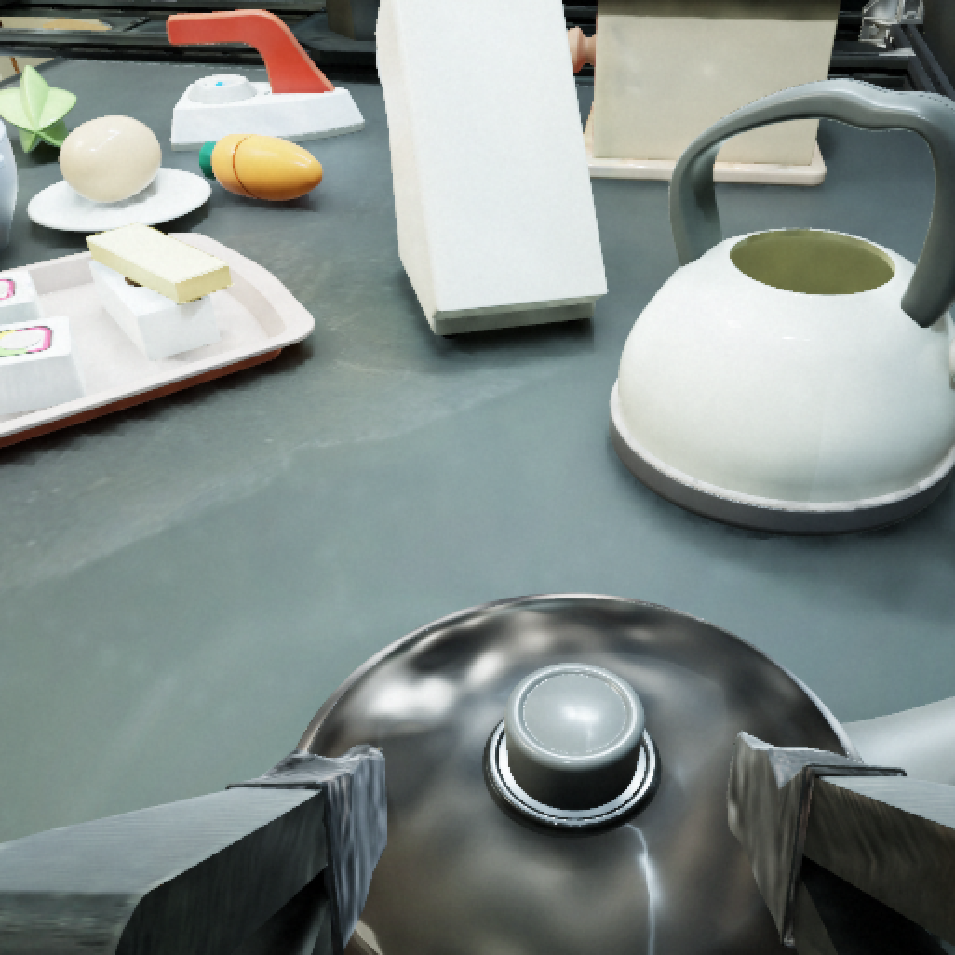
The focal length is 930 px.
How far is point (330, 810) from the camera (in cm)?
11.1
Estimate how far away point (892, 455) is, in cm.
29.1
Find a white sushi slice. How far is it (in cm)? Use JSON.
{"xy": [45, 363], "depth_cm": 36.3}
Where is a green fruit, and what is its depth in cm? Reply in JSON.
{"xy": [45, 123], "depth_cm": 59.7}
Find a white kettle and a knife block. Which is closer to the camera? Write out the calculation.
White kettle: pixel (807, 427), depth ≈ 28.6 cm
Knife block: pixel (516, 99), depth ≈ 38.3 cm
Comparison: 28.6 < 38.3
Closer: white kettle
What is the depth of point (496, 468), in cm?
34.1
